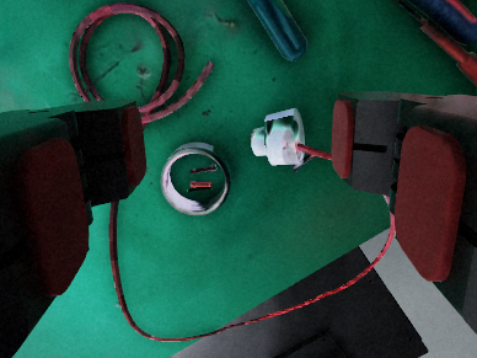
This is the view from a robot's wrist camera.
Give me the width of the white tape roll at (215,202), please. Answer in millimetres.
Roughly 51 millimetres.
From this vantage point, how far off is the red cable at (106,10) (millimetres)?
Around 202 millimetres.
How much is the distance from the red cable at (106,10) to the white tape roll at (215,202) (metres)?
Estimated: 0.146 metres.
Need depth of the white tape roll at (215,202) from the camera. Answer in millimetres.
236 millimetres or so.
